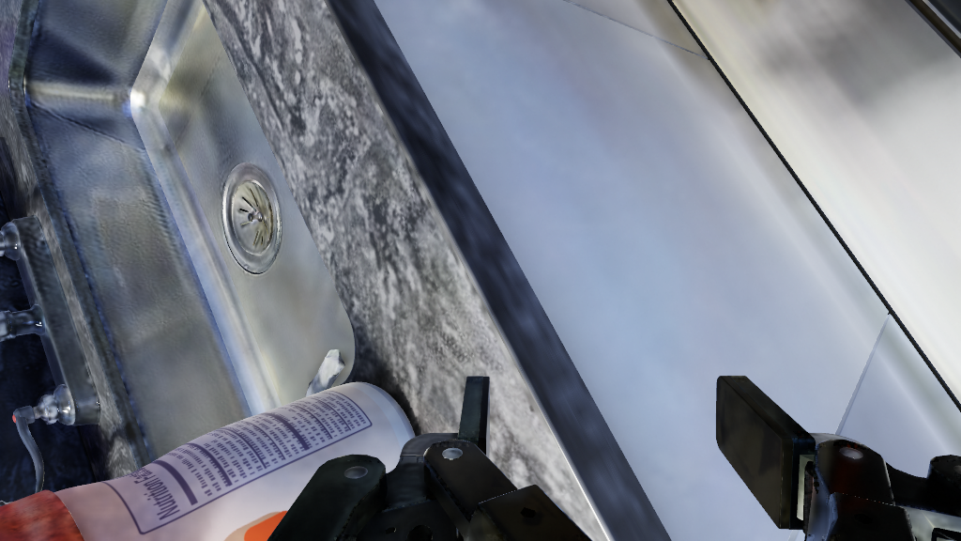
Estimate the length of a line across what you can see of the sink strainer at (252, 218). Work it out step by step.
Actual size: about 8.2 cm
Endpoints: (249, 181), (255, 254)
Size in the image = sqrt((255 - 249)^2 + (254 - 181)^2) = 73 px
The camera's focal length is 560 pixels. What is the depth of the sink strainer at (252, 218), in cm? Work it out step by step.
Depth = focal length * actual size / size in the image = 560 * 8.2 / 73 = 62.9 cm
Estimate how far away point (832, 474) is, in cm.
10.4
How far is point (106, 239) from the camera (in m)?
0.638
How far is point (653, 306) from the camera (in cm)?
37.5
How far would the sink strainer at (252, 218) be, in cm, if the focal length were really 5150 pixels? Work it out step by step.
Depth = focal length * actual size / size in the image = 5150 * 8.2 / 73 = 578.5 cm
